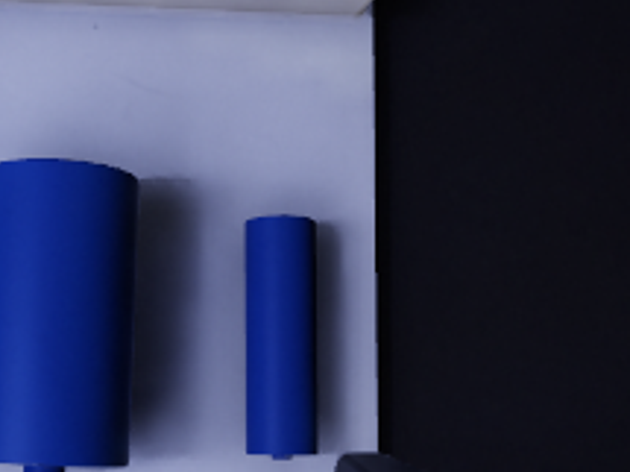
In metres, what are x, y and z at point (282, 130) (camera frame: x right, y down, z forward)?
(-0.008, -0.023, 0.254)

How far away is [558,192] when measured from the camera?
0.277 m

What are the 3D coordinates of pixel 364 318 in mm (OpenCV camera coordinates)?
(10, 18, 252)

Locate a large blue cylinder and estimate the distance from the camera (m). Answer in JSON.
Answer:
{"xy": [27, 282], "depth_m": 0.200}

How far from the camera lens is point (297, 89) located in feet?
0.842

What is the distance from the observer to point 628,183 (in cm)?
28.3

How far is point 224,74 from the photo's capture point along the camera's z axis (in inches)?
9.94

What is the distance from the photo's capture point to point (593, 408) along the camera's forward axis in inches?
10.66

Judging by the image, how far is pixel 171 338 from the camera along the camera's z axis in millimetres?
239

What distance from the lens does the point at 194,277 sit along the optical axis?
0.797 ft

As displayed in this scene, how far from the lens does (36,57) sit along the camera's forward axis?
9.49 inches
